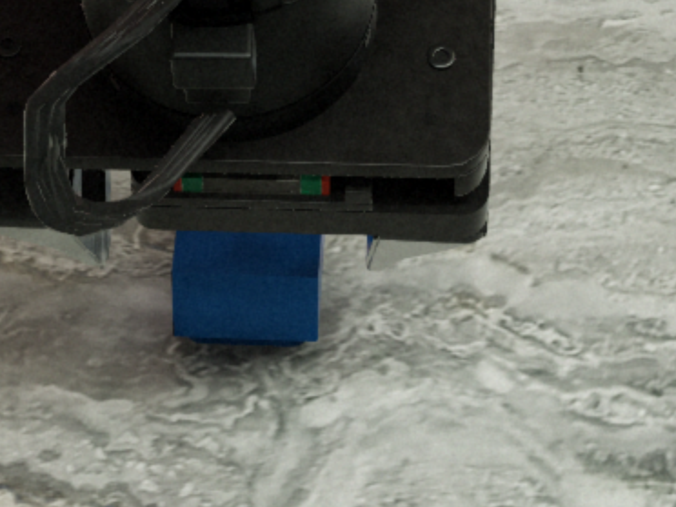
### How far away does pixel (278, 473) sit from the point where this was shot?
762 mm

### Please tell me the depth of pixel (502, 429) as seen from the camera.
772 mm

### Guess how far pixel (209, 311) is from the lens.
779 mm

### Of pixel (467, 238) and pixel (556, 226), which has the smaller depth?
Pixel (467, 238)

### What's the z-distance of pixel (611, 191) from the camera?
832 mm

